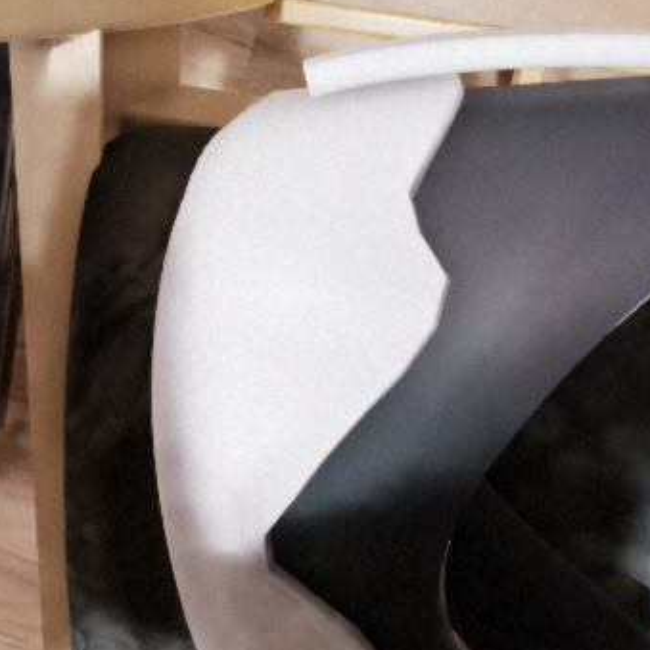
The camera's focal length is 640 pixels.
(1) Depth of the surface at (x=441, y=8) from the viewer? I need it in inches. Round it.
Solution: 23 in
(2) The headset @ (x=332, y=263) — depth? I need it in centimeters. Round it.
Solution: 10 cm
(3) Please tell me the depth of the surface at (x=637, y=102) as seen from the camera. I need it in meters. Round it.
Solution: 0.10 m
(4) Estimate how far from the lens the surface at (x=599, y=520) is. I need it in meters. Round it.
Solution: 0.23 m
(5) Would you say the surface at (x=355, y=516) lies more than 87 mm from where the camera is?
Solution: yes
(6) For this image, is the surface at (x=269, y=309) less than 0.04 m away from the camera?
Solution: no
